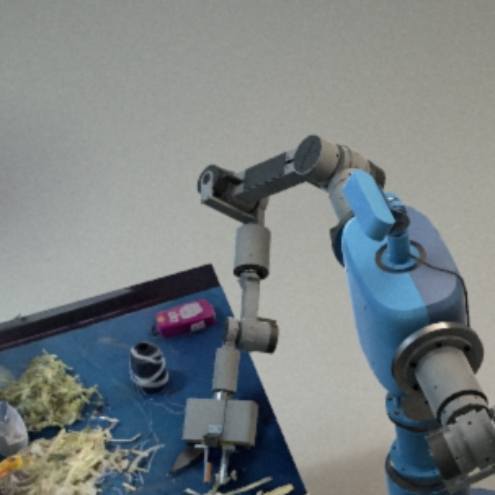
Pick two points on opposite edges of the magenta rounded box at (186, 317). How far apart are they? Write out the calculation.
Physical size: about 13.8 cm
Endpoints: (152, 328), (213, 310)
Size in pixels = sqrt((213 - 152)^2 + (328 - 310)^2) = 64 px
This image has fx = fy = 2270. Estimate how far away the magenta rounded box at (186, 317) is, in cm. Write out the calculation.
Distance = focal length * physical size / size in pixels = 2270 * 13.8 / 64 = 489.5 cm
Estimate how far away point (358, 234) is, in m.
4.144
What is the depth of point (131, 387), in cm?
466.8
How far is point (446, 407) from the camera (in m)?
3.891
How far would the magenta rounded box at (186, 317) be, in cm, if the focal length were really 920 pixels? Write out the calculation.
Distance = focal length * physical size / size in pixels = 920 * 13.8 / 64 = 198.4 cm
